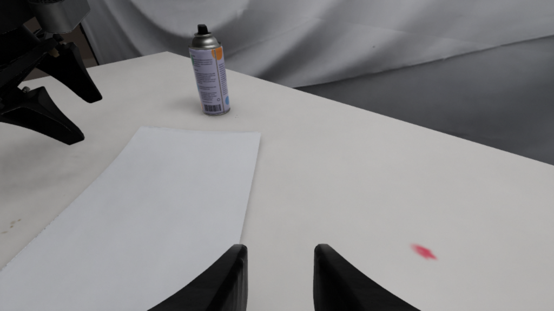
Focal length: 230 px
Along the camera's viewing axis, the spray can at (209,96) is 44.8 centimeters out.
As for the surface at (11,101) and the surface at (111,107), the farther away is the surface at (111,107).
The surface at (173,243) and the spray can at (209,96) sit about 29.5 centimeters from each other.
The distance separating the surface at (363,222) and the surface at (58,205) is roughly 37.4 centimeters.
